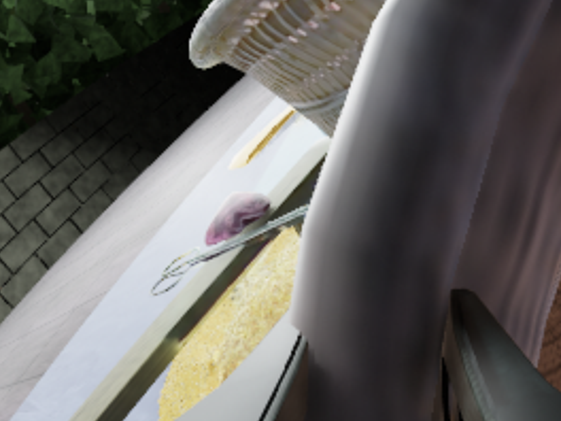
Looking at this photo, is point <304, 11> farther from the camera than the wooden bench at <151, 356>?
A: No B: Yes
A
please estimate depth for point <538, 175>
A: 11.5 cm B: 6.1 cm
A
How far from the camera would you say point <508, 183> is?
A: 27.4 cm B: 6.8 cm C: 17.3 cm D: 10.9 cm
D
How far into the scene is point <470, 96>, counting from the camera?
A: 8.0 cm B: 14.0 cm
A
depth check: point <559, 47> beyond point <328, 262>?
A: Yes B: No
A
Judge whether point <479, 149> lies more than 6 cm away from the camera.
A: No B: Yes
B
